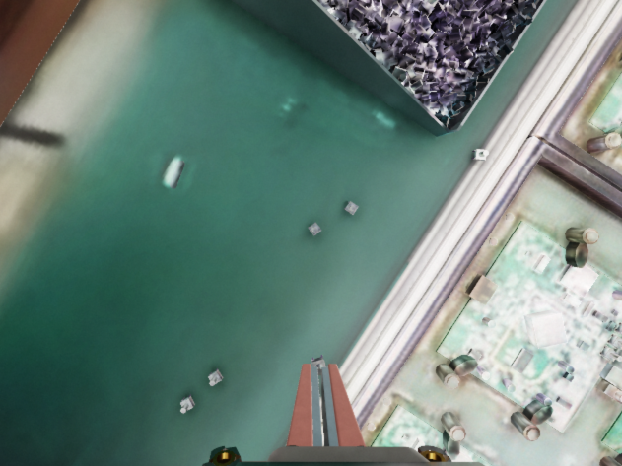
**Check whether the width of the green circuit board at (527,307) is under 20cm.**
yes

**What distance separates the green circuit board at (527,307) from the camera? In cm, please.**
about 21.4cm

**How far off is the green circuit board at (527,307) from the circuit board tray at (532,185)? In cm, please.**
about 7.8cm

